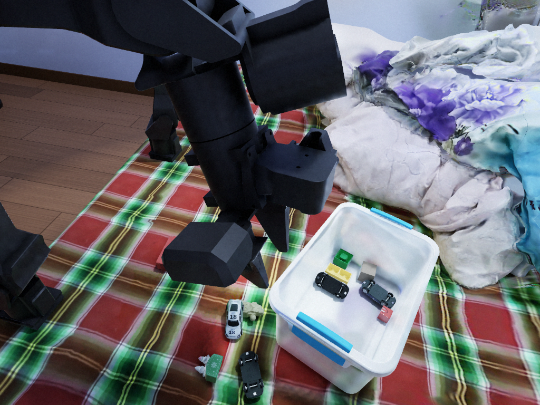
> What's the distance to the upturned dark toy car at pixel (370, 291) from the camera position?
about 22.1in
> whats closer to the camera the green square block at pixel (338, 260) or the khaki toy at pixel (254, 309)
the khaki toy
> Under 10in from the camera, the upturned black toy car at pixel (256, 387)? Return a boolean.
false
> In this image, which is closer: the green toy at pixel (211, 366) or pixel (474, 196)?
the green toy at pixel (211, 366)
